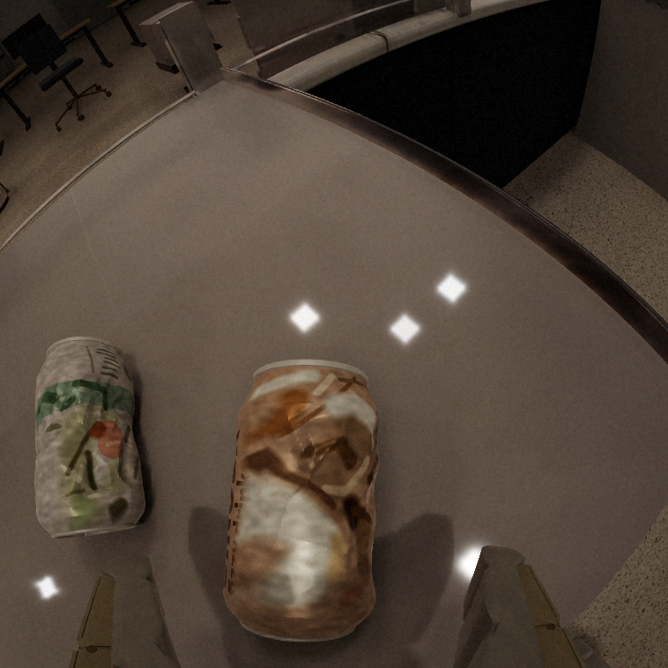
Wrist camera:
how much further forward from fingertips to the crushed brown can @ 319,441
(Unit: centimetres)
3.6 cm
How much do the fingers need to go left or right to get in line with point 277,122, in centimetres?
Left by 2.1 cm
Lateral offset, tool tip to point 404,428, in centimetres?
Right by 5.0 cm
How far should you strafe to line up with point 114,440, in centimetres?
Left by 10.4 cm
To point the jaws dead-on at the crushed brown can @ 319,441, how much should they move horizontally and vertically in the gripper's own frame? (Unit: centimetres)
Right by 0.2 cm, up by 3.1 cm
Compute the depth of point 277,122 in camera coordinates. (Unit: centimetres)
33.5 cm
